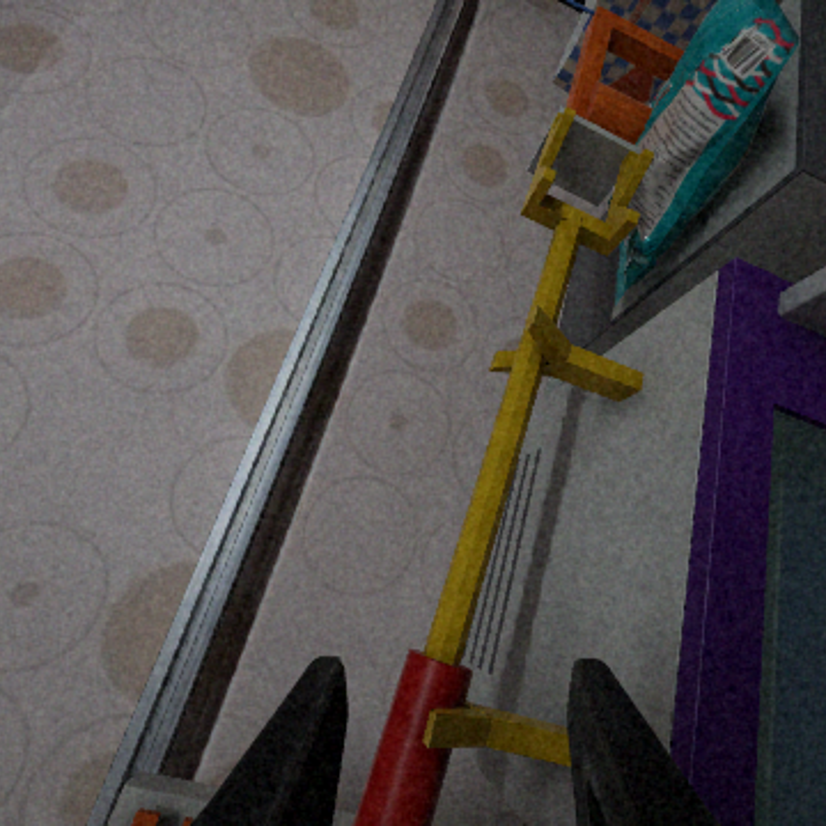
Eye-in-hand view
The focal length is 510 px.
Relative to my fingers, the stick seen at (x=416, y=788) is on my left.
The lateral offset of the point at (x=324, y=331) from the gripper fingertips is 12.8 centimetres to the left.
Counting only the direction the gripper points, the stick seen at (x=416, y=788) is ahead of the jaw tips by 2.0 centimetres.
